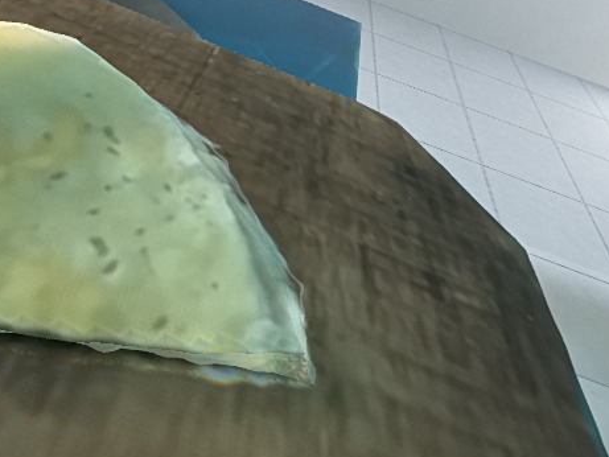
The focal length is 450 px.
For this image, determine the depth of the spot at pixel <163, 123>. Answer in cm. ~8.1 cm
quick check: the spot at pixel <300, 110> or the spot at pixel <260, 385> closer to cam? The spot at pixel <260, 385>
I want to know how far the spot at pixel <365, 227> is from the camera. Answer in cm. ~9.5 cm
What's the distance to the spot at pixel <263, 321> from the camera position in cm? ~6.6 cm
